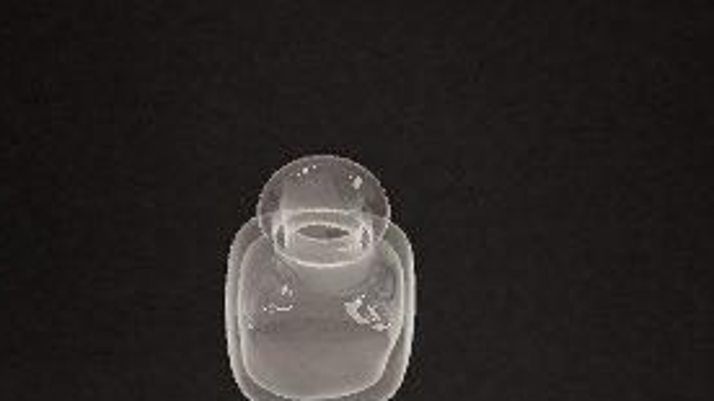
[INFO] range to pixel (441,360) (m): 0.146
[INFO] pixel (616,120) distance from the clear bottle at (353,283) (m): 0.025
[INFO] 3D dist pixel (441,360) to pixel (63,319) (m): 0.039
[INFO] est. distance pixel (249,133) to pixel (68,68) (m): 0.016
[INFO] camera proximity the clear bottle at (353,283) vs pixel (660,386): clear bottle at (353,283)
